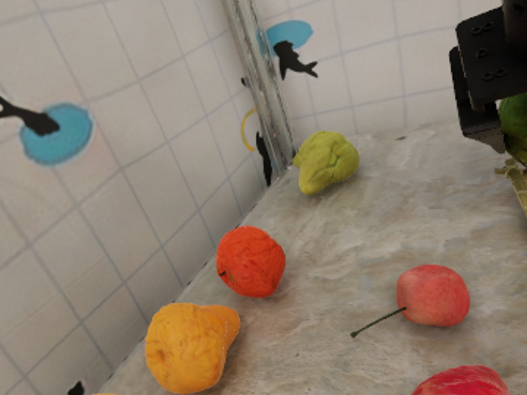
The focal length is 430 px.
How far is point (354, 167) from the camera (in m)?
0.526
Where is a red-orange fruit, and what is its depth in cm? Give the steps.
Pixel: (261, 261)
Opposite edges: (218, 245), (280, 277)
Size in pixels = √((280 - 218)² + (277 - 245)²) = 70 px
Actual size ≈ 6.2 cm
Depth = focal length × actual size / size in pixels = 430 × 6.2 / 70 = 38.1 cm
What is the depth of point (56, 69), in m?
0.410
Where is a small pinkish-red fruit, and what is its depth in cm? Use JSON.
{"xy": [445, 297], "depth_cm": 27.2}
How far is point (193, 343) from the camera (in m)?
0.300
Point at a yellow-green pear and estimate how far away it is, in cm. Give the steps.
Pixel: (322, 148)
Opposite edges: (300, 170), (352, 145)
Size in pixels = √((352 - 300)² + (170 - 145)²) = 58 px
Actual size ≈ 7.2 cm
Depth = focal length × actual size / size in pixels = 430 × 7.2 / 58 = 53.4 cm
